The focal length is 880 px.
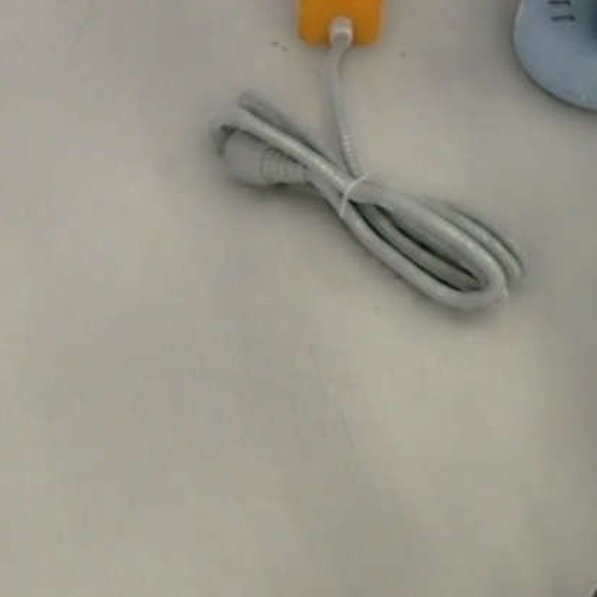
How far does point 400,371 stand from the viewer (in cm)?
42.2

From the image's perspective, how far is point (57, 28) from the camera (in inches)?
22.16

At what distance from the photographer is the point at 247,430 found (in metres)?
0.400

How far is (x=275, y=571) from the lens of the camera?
359 millimetres

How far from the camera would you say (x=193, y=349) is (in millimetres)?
427

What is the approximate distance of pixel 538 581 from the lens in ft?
1.179

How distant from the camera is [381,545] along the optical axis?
0.367 metres

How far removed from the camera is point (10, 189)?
48.6cm

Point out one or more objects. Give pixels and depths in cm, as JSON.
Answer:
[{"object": "bundled power cord", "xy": [317, 166], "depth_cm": 44.9}, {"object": "round blue socket", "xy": [573, 6], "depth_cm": 52.9}]
